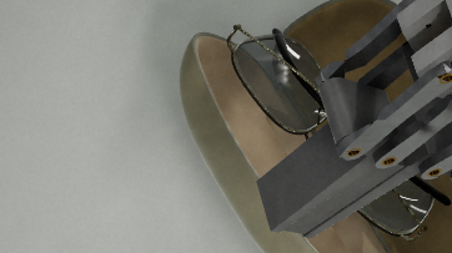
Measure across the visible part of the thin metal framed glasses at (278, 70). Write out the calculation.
True size ≈ 5.9 cm
Edges: (248, 32), (320, 124)
Apparent size = sqrt((320 - 248)^2 + (124 - 32)^2) = 117 px
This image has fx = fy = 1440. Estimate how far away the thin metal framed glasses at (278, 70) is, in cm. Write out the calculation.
Depth = focal length * true size / apparent size = 1440 * 5.9 / 117 = 72.6 cm
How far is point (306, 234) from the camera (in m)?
0.570
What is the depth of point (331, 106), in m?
0.509
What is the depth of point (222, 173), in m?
0.673
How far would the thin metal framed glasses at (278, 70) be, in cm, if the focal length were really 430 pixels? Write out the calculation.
Depth = focal length * true size / apparent size = 430 * 5.9 / 117 = 21.7 cm
